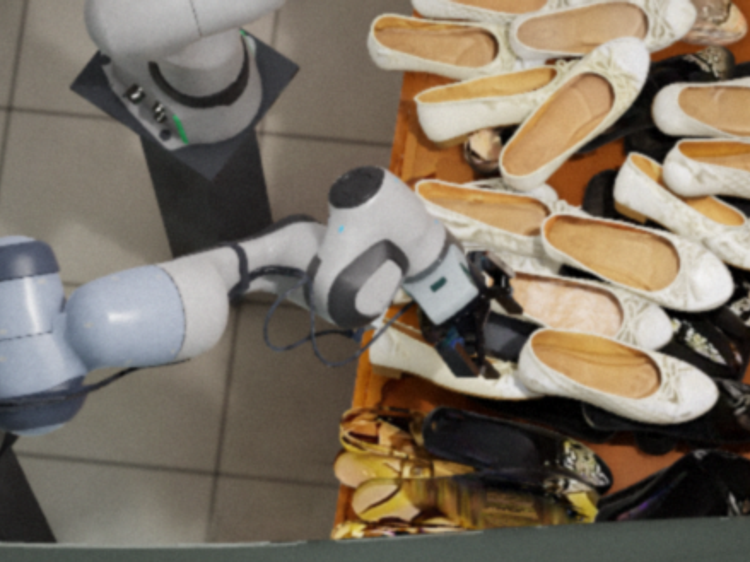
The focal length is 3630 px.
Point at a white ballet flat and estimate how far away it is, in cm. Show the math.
Pixel: (578, 91)
Endpoints: (507, 181), (645, 42)
Size in pixels = sqrt((645 - 507)^2 + (181 - 42)^2) = 196 px
Physical size ≈ 25.2 cm
Distance from the camera = focal length * physical size / size in pixels = 3630 * 25.2 / 196 = 466.7 cm
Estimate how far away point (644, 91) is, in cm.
465.1
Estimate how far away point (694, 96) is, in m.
4.605
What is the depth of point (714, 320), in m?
4.569
